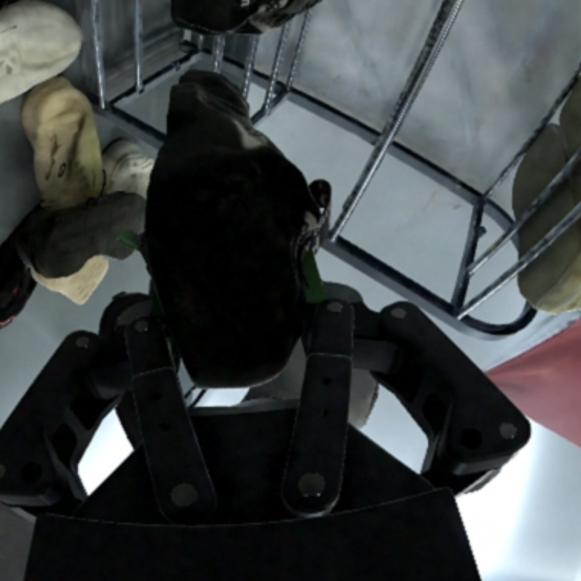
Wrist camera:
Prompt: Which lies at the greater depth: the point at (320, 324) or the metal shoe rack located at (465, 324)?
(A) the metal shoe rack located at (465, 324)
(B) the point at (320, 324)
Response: (A) the metal shoe rack located at (465, 324)

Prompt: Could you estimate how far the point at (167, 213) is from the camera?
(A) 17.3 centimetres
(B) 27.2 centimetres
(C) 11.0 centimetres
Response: (C) 11.0 centimetres

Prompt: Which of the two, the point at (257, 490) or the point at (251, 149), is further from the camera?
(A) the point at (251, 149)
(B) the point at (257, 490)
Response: (A) the point at (251, 149)

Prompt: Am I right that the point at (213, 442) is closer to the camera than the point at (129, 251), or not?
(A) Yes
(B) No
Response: (A) Yes

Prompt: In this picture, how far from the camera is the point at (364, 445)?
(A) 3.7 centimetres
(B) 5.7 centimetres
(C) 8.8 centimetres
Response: (C) 8.8 centimetres

